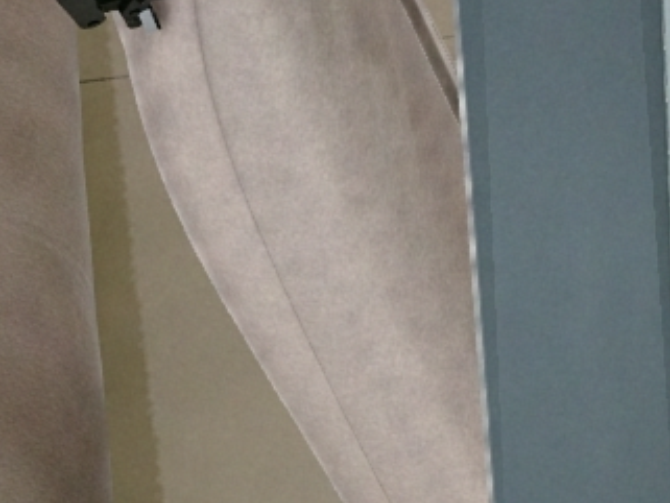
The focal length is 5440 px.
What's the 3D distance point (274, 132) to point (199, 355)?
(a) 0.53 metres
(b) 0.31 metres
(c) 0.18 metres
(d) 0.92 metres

d

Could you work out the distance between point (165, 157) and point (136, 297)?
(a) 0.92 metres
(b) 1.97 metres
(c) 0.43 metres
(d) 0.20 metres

a

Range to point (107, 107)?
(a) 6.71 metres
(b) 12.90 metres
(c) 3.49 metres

c

